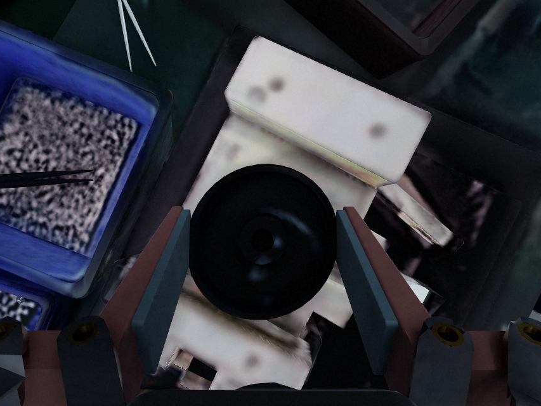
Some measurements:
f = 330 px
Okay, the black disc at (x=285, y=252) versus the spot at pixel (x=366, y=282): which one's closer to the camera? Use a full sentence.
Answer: Comparing the black disc at (x=285, y=252) with the spot at pixel (x=366, y=282), the nearer to the camera is the spot at pixel (x=366, y=282).
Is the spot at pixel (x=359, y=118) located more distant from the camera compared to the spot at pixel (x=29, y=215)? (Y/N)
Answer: N.
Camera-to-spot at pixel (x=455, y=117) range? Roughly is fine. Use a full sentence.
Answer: The distance from the camera to the spot at pixel (x=455, y=117) is 26cm.
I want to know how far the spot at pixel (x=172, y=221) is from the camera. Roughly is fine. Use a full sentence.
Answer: From the look of it, the spot at pixel (x=172, y=221) is 12cm from the camera.
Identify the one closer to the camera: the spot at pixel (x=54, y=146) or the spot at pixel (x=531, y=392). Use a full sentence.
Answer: Between the spot at pixel (x=531, y=392) and the spot at pixel (x=54, y=146), the nearer to the camera turns out to be the spot at pixel (x=531, y=392).
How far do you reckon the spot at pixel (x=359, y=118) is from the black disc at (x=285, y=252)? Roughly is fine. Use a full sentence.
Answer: distance from the spot at pixel (x=359, y=118) to the black disc at (x=285, y=252) is roughly 7cm
